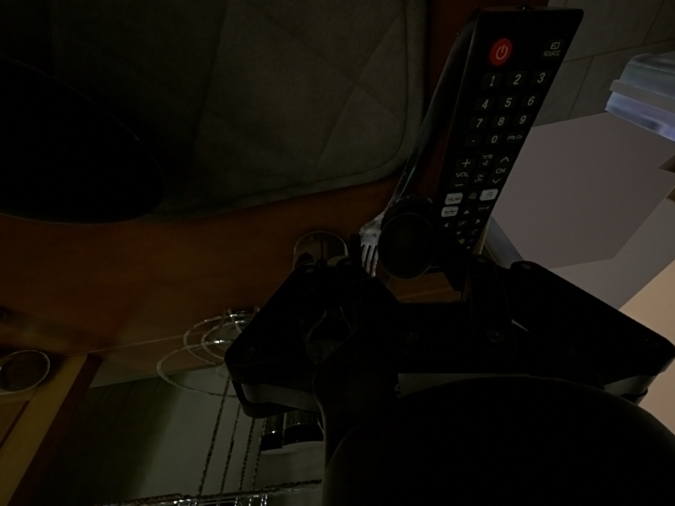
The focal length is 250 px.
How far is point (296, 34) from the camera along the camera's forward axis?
0.11 meters

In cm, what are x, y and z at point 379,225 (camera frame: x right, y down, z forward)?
(3.6, -2.2, 19.5)

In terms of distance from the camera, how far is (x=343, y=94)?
127mm

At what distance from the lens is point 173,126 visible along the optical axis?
0.14 metres

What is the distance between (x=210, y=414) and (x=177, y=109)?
0.39 meters

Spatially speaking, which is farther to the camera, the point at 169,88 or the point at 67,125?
the point at 169,88

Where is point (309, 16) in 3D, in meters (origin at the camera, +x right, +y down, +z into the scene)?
(-0.010, -0.099, 0.107)

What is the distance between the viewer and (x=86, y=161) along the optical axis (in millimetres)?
107

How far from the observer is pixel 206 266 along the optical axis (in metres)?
0.23

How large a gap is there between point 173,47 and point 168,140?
0.148ft

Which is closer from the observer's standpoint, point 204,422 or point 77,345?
point 77,345

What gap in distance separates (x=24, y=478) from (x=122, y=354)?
119mm

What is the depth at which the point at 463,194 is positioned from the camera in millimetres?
152

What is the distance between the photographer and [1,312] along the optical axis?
0.879ft

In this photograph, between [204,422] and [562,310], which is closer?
[562,310]

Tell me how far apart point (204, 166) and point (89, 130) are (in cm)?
5.2

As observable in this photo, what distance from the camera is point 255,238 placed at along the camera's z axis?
208 millimetres
